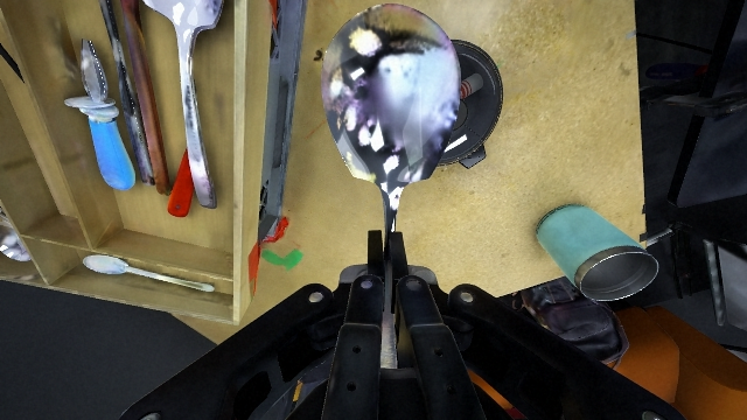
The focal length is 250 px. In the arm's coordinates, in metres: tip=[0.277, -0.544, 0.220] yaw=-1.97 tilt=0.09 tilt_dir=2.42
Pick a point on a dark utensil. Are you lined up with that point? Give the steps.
Dark utensil: pixel (142, 156)
Where the gripper would land: (383, 131)
Error right in the image: about -0.224 m
Error up in the image: about 0.009 m, ignoring height (the point only appears below the landing spot because of the viewpoint)
Image right, in the arm's axes = (cos(yaw), sin(yaw)) = (cos(-1.97), sin(-1.97)) = (-0.389, -0.921)
Image up, in the arm's axes = (-sin(yaw), cos(yaw)) = (0.921, -0.389)
Move = error right * image right + error up * image up = -0.224 * (-0.389, -0.921) + 0.009 * (0.921, -0.389) = (0.095, 0.203) m
Goal = tip + move = (0.277, -0.544) + (0.095, 0.203) = (0.372, -0.341) m
Distance to move = sqrt(0.095^2 + 0.203^2) = 0.224 m
Lined up (within 0.02 m)? 0.224 >= 0.02, so no
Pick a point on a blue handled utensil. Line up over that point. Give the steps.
Blue handled utensil: pixel (105, 138)
Where the gripper would land: (383, 131)
Error right in the image: about -0.238 m
Error up in the image: about 0.029 m, ignoring height (the point only appears below the landing spot because of the viewpoint)
Image right, in the arm's axes = (cos(yaw), sin(yaw)) = (cos(-1.97), sin(-1.97)) = (-0.389, -0.921)
Image up, in the arm's axes = (-sin(yaw), cos(yaw)) = (0.921, -0.389)
Move = error right * image right + error up * image up = -0.238 * (-0.389, -0.921) + 0.029 * (0.921, -0.389) = (0.119, 0.208) m
Goal = tip + move = (0.277, -0.544) + (0.119, 0.208) = (0.396, -0.336) m
Distance to move = sqrt(0.119^2 + 0.208^2) = 0.240 m
Lined up to begin with (within 0.02 m)? 0.240 >= 0.02, so no
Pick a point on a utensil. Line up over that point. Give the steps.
Utensil: pixel (90, 260)
Where the gripper would land: (383, 131)
Error right in the image: about -0.353 m
Error up in the image: about -0.124 m
Image right, in the arm's axes = (cos(yaw), sin(yaw)) = (cos(-1.97), sin(-1.97)) = (-0.389, -0.921)
Image up, in the arm's axes = (-sin(yaw), cos(yaw)) = (0.921, -0.389)
Move = error right * image right + error up * image up = -0.353 * (-0.389, -0.921) + (-0.124) * (0.921, -0.389) = (0.023, 0.373) m
Goal = tip + move = (0.277, -0.544) + (0.023, 0.373) = (0.300, -0.171) m
Distance to move = sqrt(0.023^2 + 0.373^2) = 0.374 m
Lined up to begin with (within 0.02 m)? 0.374 >= 0.02, so no
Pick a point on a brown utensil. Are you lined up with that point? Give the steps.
Brown utensil: pixel (154, 153)
Where the gripper would land: (383, 131)
Error right in the image: about -0.210 m
Error up in the image: about 0.012 m, ignoring height (the point only appears below the landing spot because of the viewpoint)
Image right, in the arm's axes = (cos(yaw), sin(yaw)) = (cos(-1.97), sin(-1.97)) = (-0.389, -0.921)
Image up, in the arm's axes = (-sin(yaw), cos(yaw)) = (0.921, -0.389)
Move = error right * image right + error up * image up = -0.210 * (-0.389, -0.921) + 0.012 * (0.921, -0.389) = (0.093, 0.189) m
Goal = tip + move = (0.277, -0.544) + (0.093, 0.189) = (0.370, -0.355) m
Distance to move = sqrt(0.093^2 + 0.189^2) = 0.211 m
Lined up (within 0.02 m)? 0.211 >= 0.02, so no
